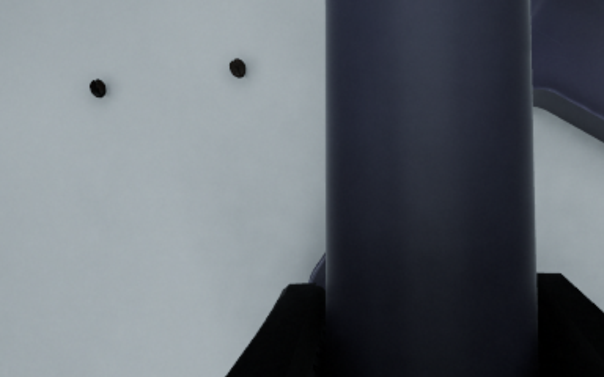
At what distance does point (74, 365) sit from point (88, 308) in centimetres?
2.5

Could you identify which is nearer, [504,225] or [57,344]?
[504,225]

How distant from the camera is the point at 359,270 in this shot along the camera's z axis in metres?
0.075

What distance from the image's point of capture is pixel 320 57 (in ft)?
1.044

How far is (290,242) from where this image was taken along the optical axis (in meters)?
0.299

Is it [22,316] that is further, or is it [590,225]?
[22,316]

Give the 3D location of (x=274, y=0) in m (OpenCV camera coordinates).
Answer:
(-0.015, -0.104, 0.331)

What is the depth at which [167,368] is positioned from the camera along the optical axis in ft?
0.974

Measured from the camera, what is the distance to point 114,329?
1.004 ft

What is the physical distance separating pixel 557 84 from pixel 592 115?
3.1cm

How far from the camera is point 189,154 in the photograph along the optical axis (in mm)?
319

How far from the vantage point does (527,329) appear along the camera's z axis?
0.074 m

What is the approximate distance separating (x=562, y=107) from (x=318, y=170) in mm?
121

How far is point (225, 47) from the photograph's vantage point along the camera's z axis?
33.0 centimetres

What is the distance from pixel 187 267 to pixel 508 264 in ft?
0.813

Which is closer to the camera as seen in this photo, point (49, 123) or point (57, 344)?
point (57, 344)

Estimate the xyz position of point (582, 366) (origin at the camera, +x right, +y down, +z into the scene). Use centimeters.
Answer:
(3.2, 2.0, 6.9)
